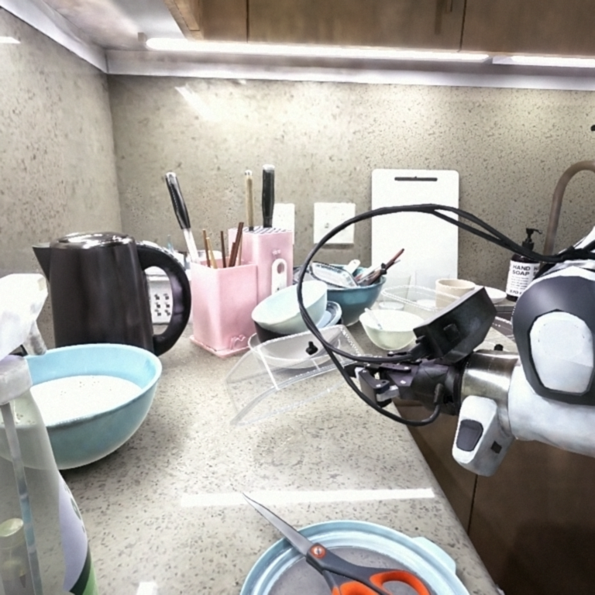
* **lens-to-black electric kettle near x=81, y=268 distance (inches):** 24
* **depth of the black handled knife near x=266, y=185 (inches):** 35
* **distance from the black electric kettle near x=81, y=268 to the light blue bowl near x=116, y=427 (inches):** 10
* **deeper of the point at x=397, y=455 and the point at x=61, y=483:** point at x=397, y=455
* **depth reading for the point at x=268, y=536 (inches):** 16
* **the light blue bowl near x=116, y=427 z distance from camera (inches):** 19
